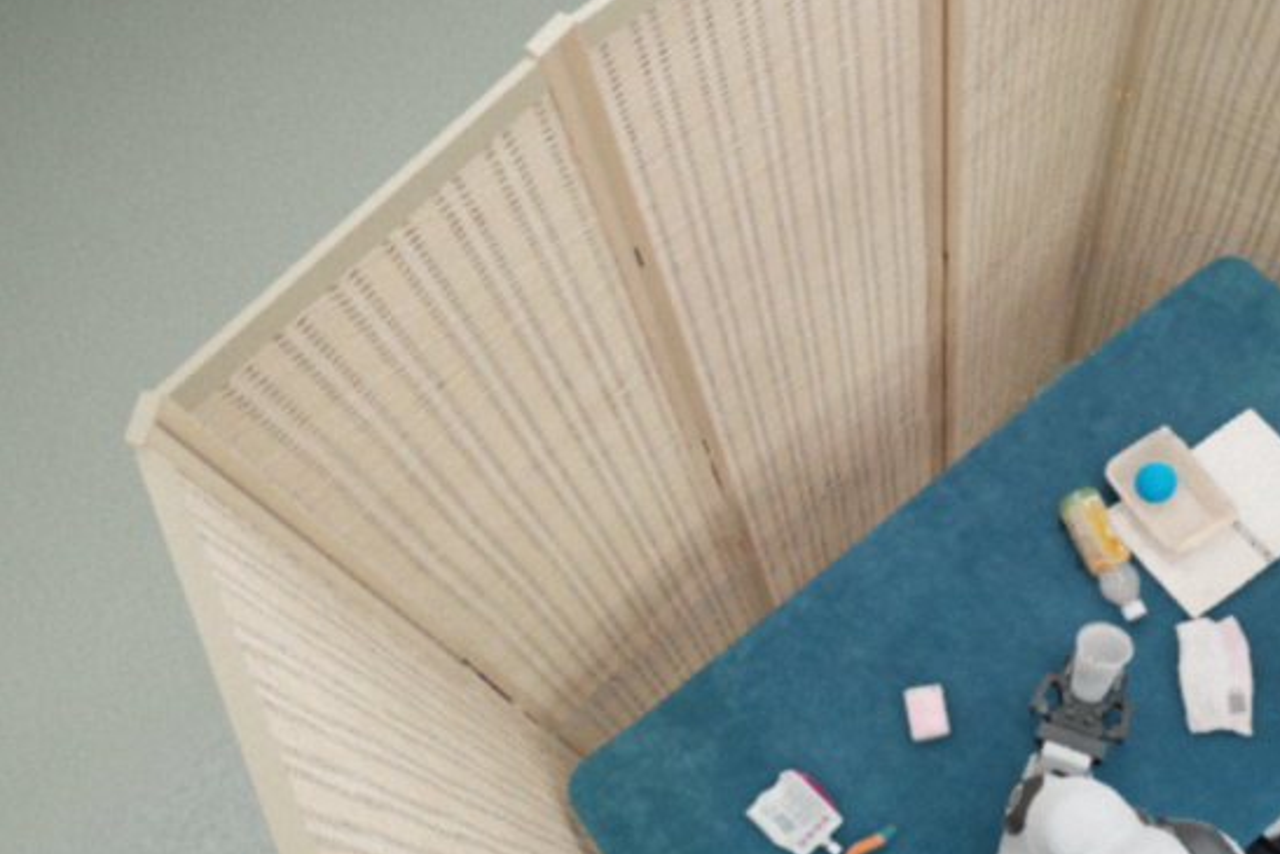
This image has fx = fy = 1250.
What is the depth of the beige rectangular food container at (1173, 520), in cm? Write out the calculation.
Real size ≈ 18.7 cm
Edges: (1132, 445), (1210, 540)
Size in pixels = √((1210 - 1132)² + (540 - 445)²) = 123 px
Depth = focal length · real size / size in pixels = 1250 · 18.7 / 123 = 190.0 cm
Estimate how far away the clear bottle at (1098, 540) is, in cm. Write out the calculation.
Real size ≈ 18.7 cm
Edges: (1074, 493), (1131, 603)
Size in pixels = √((1131 - 1074)² + (603 - 493)²) = 124 px
Depth = focal length · real size / size in pixels = 1250 · 18.7 / 124 = 188.5 cm
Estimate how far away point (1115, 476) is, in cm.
193.3
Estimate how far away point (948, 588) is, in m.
1.949
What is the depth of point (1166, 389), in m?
2.001
